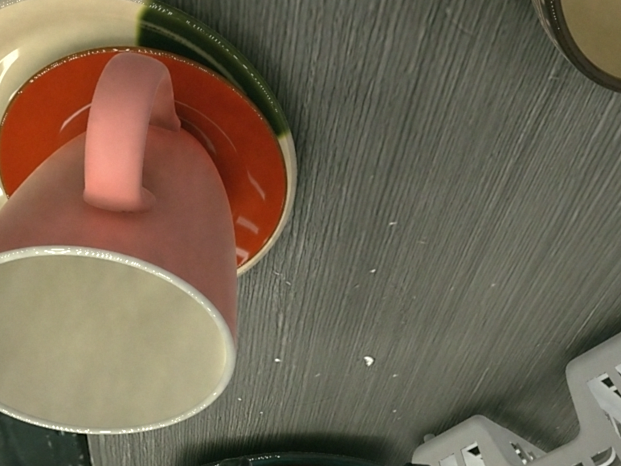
Input: How far from pixel (304, 278) is pixel (572, 271) (mm)? Format: JSON
Output: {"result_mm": 165}
Input: Compute the depth of pixel (106, 190) in camera coordinates. [mm] Format: JSON
Output: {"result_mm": 123}
Input: Tell me whether pixel (184, 280) is closer to the camera than pixel (304, 278). Format: JSON
Output: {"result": true}
Input: Which one is closer to the lens, pixel (380, 11) or pixel (435, 295), in this image? Format: JSON
Output: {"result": "pixel (380, 11)"}
Input: Distance to pixel (572, 271) exceeds distance to pixel (251, 157) by how much (mm)? Format: JSON
Output: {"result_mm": 83}
Input: Tell me the distance between pixel (251, 157) and pixel (184, 280). [mm] Format: JSON
Output: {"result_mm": 102}
